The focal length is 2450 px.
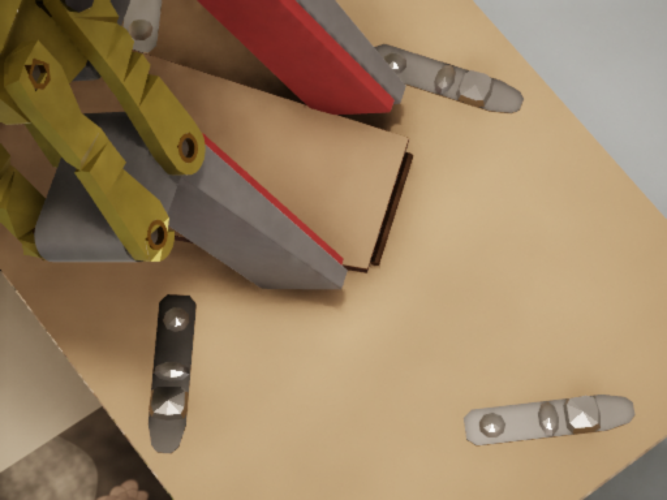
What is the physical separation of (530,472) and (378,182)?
76mm

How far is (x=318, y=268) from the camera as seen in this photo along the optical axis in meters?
0.53

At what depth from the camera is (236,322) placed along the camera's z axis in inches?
21.62

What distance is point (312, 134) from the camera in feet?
1.85

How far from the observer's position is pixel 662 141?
2.086ft

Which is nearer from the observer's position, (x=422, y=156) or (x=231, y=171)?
(x=231, y=171)

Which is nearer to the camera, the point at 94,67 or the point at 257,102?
the point at 94,67

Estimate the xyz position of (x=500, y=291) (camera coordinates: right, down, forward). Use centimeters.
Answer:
(3.8, 0.9, 55.1)

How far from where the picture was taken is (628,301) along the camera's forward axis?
549 millimetres

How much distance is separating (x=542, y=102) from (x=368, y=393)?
8.3 centimetres

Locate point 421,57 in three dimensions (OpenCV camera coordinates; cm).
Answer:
(2.1, -4.5, 57.5)

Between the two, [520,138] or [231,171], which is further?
[520,138]

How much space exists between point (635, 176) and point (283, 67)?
123 millimetres

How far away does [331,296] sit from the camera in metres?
0.55

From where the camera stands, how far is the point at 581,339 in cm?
54.6

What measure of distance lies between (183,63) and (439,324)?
8.9cm

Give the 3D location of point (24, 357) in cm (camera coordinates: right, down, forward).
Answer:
(-7.7, 2.7, 60.7)

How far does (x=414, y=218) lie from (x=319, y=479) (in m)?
0.07

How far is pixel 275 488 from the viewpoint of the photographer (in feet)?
1.75

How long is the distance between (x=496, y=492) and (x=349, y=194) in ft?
0.25

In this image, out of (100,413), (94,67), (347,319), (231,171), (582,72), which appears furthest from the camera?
(582,72)

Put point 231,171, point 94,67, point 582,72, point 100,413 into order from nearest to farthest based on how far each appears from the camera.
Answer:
point 94,67 → point 231,171 → point 100,413 → point 582,72

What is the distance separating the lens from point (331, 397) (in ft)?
1.78
